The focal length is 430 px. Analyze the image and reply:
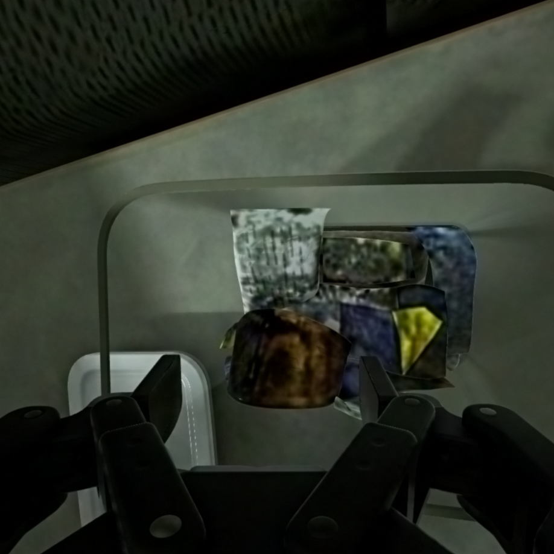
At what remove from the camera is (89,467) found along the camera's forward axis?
4.46 inches

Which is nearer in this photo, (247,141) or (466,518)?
(466,518)

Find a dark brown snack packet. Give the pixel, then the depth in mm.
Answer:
(288, 358), 201 mm

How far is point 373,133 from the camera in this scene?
27.0 cm

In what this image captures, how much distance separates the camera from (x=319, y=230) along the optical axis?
0.202 meters

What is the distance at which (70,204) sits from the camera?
33.3 centimetres

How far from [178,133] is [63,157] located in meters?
0.281

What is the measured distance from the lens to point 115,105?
1.360 feet

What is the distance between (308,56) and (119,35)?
172mm

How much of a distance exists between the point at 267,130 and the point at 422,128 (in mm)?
101

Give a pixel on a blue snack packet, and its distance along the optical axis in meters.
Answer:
(447,251), 0.221 meters

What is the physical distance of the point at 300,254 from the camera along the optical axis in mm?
209

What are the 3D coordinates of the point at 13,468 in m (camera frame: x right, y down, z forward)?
(-0.069, 0.050, 0.115)

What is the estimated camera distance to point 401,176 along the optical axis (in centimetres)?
12.6

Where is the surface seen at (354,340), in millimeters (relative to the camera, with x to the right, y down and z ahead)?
(39, 31, 210)

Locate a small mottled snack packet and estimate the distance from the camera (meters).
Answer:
[376,259], 0.216 meters

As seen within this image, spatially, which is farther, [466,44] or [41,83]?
[41,83]

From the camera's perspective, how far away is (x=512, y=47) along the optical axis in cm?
24.6

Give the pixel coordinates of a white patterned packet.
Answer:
(284,265)

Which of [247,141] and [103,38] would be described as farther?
[103,38]

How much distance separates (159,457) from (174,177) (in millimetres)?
252
